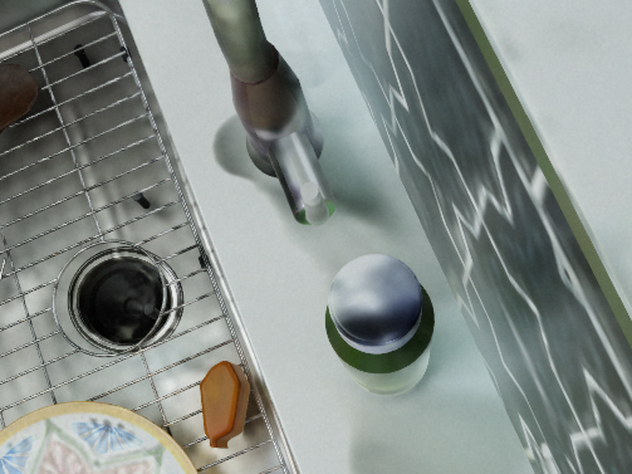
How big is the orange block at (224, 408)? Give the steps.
True size ≈ 8.5 cm
Endpoints: (224, 361), (224, 448)
Size in the image = 448 - 361 = 87 px
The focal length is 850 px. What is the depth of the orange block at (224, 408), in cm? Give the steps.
Distance = focal length · true size / size in the image = 850 · 8.5 / 87 = 83.0 cm
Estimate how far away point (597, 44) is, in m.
0.26
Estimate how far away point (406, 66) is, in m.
0.41
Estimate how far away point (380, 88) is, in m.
0.53
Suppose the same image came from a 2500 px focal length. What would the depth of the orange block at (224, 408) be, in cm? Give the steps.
Distance = focal length · true size / size in the image = 2500 · 8.5 / 87 = 244.3 cm
